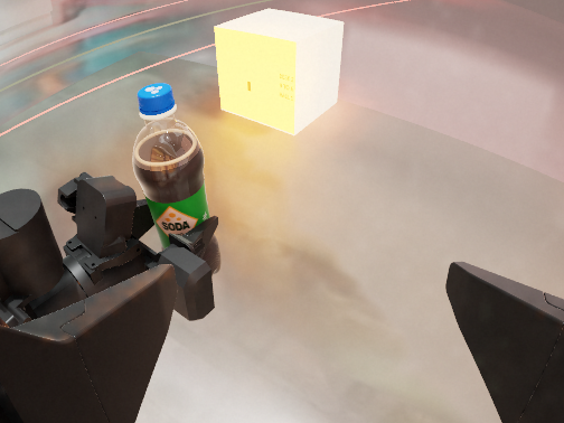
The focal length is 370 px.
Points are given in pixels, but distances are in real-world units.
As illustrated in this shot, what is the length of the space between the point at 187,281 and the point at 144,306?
0.646ft

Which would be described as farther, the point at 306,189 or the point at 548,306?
the point at 306,189

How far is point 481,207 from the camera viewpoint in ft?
5.841

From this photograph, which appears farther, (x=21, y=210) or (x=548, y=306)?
(x=21, y=210)

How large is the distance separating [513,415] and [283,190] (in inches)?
71.39

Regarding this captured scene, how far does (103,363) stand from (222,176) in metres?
1.928

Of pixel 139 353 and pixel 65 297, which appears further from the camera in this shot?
pixel 65 297

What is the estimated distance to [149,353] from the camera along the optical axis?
89 millimetres

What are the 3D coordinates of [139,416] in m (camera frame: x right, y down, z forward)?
(-0.485, 0.696, 1.060)

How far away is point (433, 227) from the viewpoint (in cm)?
168.3

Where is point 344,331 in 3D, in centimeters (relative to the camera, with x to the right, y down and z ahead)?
(22.8, 44.7, 131.2)

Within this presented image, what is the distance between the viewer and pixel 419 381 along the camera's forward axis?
1153mm

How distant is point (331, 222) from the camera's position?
171.7 cm

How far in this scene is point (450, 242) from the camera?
63.55 inches

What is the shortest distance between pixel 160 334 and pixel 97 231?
0.211 meters

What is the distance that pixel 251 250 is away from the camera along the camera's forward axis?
1598mm

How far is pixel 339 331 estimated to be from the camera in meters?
1.312
